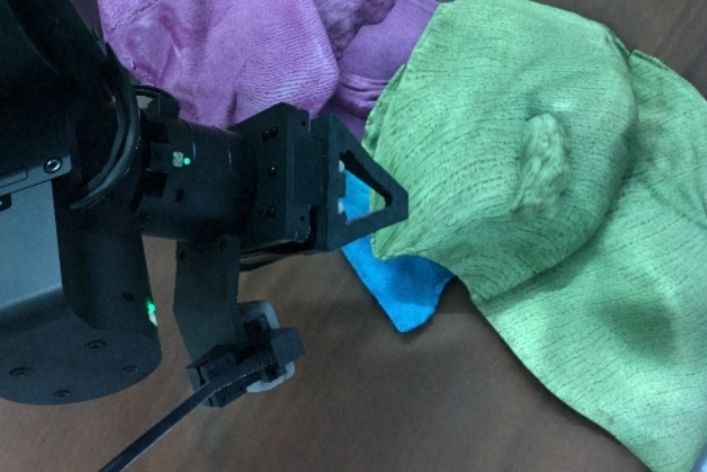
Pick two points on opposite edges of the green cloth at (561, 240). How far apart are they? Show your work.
True size ≈ 21.7 cm
Opposite edges: (494, 328), (686, 80)
Size in pixels = √((686 − 494)² + (328 − 80)²) = 314 px
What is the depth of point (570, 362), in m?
0.47
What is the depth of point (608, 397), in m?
0.47
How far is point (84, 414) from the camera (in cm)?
48.5
